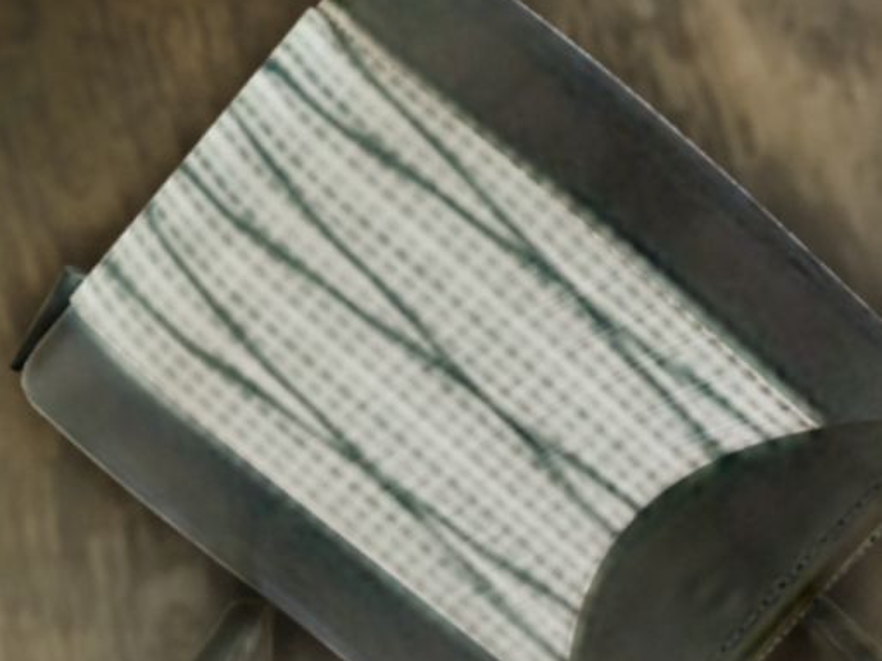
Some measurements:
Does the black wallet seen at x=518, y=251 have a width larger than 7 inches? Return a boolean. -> false
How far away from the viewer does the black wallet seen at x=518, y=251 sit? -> 0.129 meters
